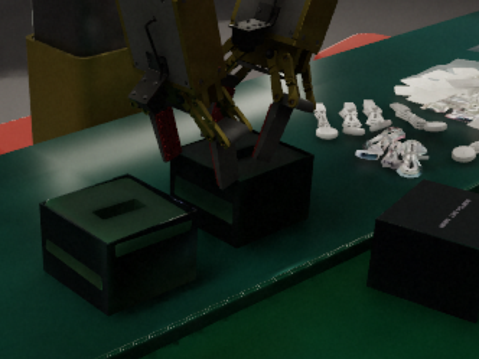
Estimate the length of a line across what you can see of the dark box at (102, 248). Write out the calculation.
Physical size ~ 16.0 cm
Edges: (43, 269), (197, 217)
Size in pixels = sqrt((197 - 43)**2 + (269 - 217)**2) = 163 px
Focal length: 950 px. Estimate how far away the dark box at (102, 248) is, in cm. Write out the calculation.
Distance = focal length * physical size / size in pixels = 950 * 16.0 / 163 = 93.3 cm
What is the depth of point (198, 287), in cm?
90.3
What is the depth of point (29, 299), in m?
0.889
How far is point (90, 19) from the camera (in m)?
1.234
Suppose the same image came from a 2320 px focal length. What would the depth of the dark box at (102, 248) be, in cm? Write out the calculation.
Distance = focal length * physical size / size in pixels = 2320 * 16.0 / 163 = 227.7 cm
